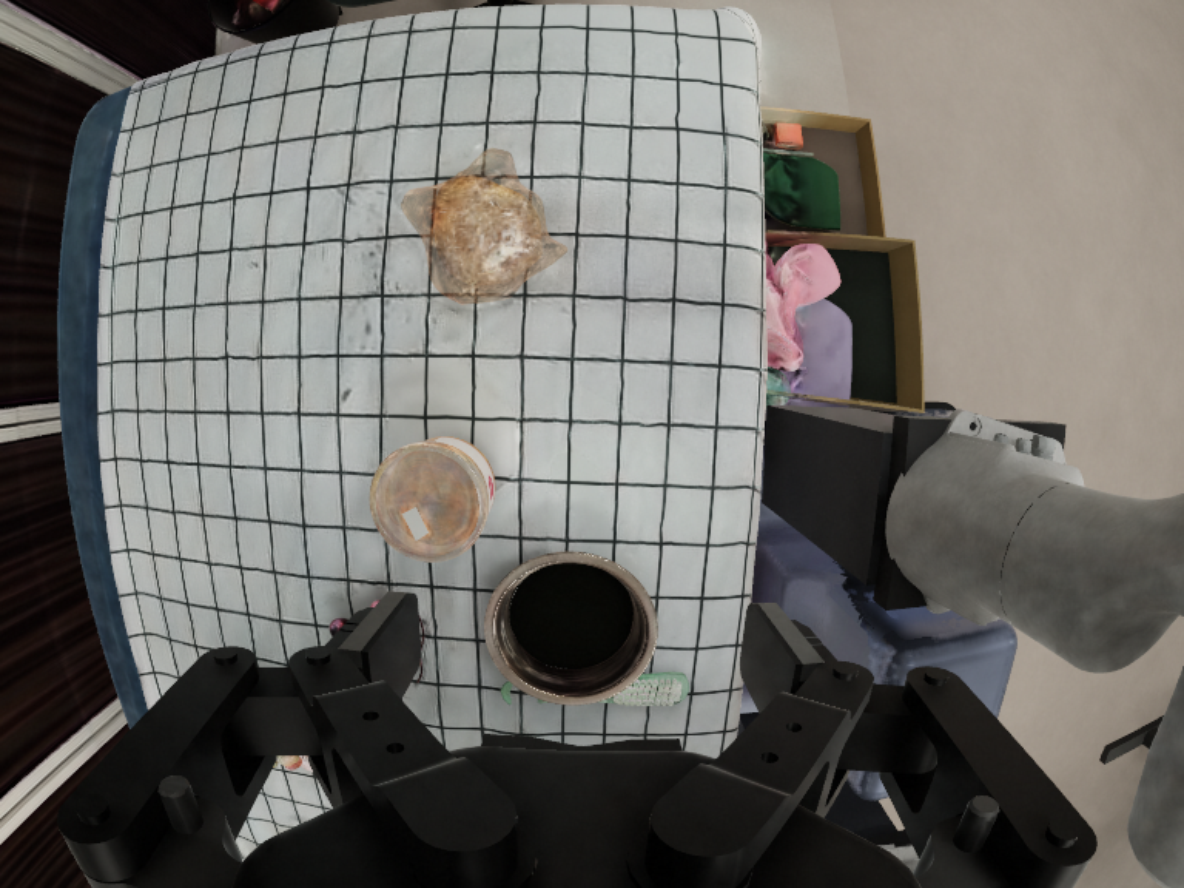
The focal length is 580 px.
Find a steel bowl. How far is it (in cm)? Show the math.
Pixel: (591, 602)
Edges: (484, 629), (658, 629)
Apparent span = 658 - 484 = 174 px
Real span: about 13.4 cm
Distance from the camera = focal length * real span / apparent span = 580 * 13.4 / 174 = 44.7 cm
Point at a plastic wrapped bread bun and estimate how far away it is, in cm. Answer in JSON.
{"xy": [504, 236], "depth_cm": 39.2}
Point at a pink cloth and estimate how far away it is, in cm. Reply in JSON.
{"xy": [807, 264], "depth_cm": 79.0}
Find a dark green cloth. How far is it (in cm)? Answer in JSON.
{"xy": [785, 184], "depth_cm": 82.2}
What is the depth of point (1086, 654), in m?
0.229
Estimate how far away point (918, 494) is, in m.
0.413
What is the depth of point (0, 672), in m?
0.445
